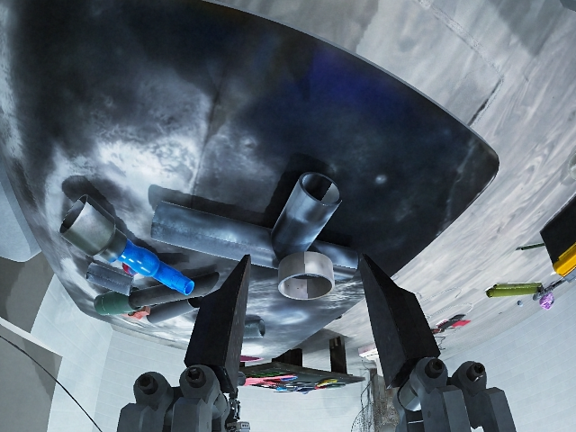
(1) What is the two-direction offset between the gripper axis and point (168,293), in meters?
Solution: In the end effector's frame, pointing the fingers straight at point (168,293) calls for a shift of 0.147 meters left and 0.144 meters down.
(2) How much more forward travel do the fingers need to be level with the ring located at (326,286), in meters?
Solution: 0.062 meters in the pointing direction.
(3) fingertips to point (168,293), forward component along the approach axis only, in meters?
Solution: Approx. 0.106 meters.
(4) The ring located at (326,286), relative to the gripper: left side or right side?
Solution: Easy: right.
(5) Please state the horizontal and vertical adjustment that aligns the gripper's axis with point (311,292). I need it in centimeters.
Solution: The gripper should go 1.2 centimeters right and 8.9 centimeters down.
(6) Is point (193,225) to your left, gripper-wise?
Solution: yes
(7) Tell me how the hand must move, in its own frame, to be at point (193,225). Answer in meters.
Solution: The hand-frame displacement from the fingertips to point (193,225) is 0.078 meters left, 0.026 meters down and 0.069 meters forward.
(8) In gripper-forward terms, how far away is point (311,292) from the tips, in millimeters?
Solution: 64 millimeters.
